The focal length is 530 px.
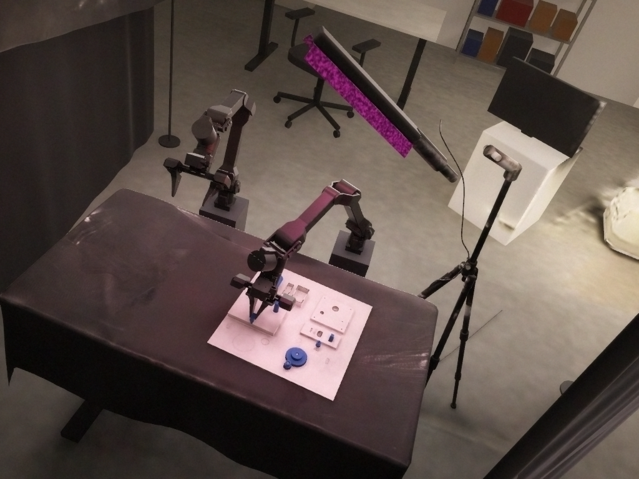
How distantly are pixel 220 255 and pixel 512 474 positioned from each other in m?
1.424

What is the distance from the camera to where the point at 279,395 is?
1.407 metres

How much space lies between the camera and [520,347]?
9.050 feet

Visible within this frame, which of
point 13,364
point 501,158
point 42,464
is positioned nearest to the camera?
point 501,158

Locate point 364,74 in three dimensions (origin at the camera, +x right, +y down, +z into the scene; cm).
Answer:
(10.0, -37.0, 118.6)

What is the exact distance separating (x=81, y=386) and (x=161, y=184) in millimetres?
1743

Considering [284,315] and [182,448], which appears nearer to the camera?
[284,315]

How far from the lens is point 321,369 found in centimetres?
149.1

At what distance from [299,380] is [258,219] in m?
1.727

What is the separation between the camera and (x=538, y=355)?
274.4 cm

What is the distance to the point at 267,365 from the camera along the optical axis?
4.800 ft

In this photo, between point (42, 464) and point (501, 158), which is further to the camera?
point (42, 464)

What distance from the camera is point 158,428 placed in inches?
80.28

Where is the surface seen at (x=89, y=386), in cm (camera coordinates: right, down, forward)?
(-67.4, 43.1, 155.1)

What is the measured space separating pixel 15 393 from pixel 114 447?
1.480 feet

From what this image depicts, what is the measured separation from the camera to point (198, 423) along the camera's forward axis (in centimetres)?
151.9

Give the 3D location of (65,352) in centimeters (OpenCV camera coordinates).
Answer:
(-71.7, 31.9, 149.6)

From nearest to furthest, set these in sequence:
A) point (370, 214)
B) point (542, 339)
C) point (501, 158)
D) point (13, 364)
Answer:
point (501, 158) → point (13, 364) → point (542, 339) → point (370, 214)

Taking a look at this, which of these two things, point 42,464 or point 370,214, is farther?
point 370,214

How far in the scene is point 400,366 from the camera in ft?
5.133

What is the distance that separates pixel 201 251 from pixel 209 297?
201mm

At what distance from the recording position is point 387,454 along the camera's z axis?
4.412 feet

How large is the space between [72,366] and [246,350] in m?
0.513
